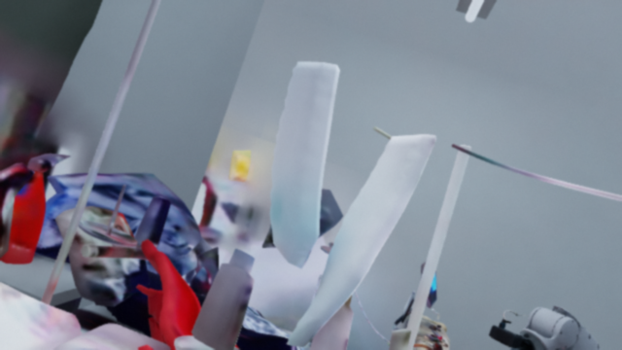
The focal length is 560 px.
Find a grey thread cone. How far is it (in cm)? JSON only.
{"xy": [230, 293], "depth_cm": 62.7}
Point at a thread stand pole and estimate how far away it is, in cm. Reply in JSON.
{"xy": [407, 343], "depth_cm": 69.3}
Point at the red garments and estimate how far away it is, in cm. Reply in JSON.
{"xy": [172, 310], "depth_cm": 88.9}
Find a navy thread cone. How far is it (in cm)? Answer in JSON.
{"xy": [155, 227], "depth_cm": 112.0}
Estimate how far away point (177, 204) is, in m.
1.953
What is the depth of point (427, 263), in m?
0.703
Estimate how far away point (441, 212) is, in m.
0.703
